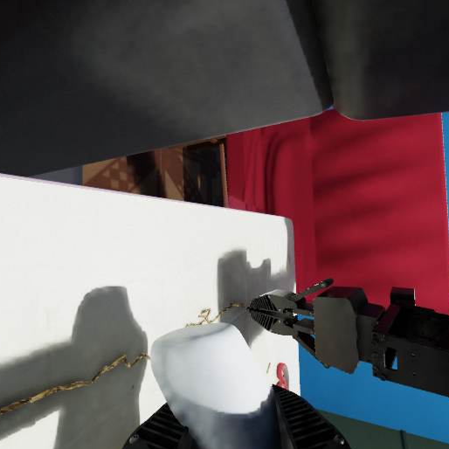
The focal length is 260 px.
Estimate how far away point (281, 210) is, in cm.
103.5
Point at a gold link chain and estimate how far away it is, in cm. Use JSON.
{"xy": [6, 409], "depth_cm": 13.0}
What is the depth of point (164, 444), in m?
0.108
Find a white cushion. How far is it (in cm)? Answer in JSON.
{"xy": [237, 423], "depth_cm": 11.2}
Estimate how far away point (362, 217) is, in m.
0.904
